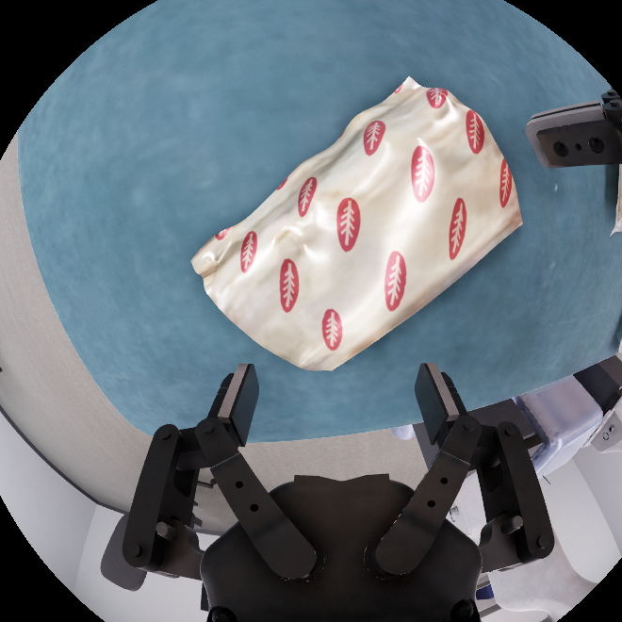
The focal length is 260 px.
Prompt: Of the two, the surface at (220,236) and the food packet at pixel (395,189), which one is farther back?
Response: The surface at (220,236).

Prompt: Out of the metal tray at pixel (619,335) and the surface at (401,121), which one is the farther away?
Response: The metal tray at pixel (619,335).

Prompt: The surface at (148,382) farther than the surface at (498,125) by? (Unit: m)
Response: 0.084 m.

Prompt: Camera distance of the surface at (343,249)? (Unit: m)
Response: 0.102 m.

